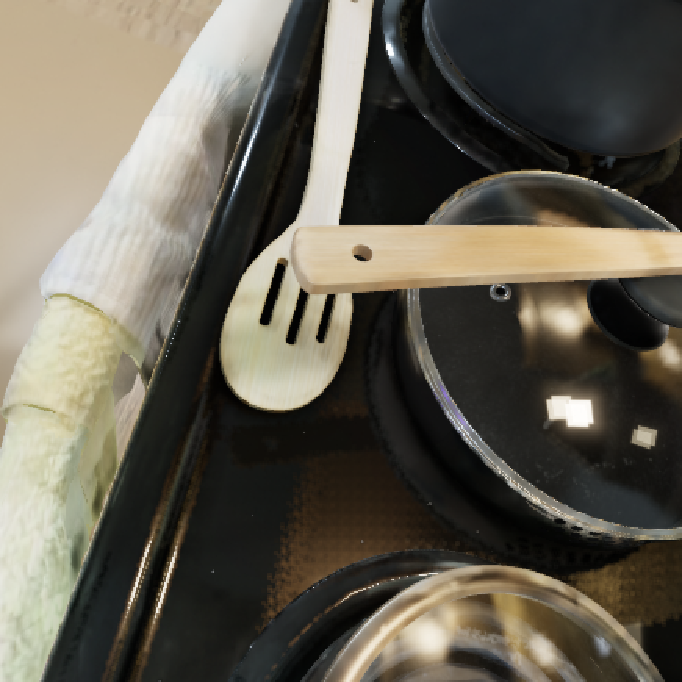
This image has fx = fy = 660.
deeper object, the point at (x=244, y=28) vs the point at (x=46, y=241) - the point at (x=46, y=241)
the point at (x=96, y=297) camera depth - 35.8 cm
the point at (x=404, y=160) z distance from camera - 39.3 cm
camera-to-point at (x=532, y=175) distance - 36.2 cm
